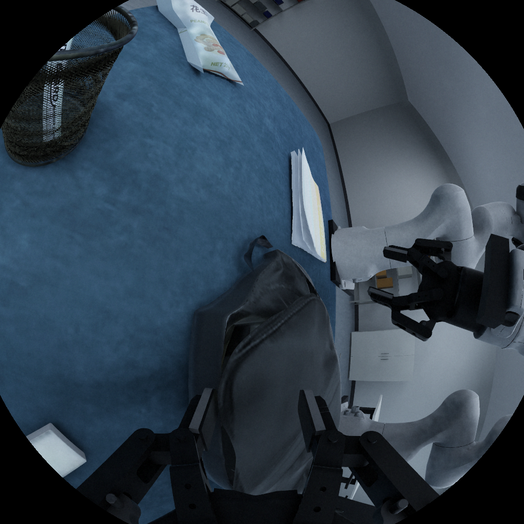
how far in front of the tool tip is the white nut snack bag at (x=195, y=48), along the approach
10.9 cm
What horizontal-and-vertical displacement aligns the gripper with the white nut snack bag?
10.1 cm left, then 41.4 cm up
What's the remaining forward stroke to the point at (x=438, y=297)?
7.0 cm
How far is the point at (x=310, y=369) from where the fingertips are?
10.4 cm
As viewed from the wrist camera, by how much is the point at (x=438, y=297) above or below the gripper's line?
4.1 cm up
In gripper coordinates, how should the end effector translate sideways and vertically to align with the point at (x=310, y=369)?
5.4 cm right, then 3.4 cm down
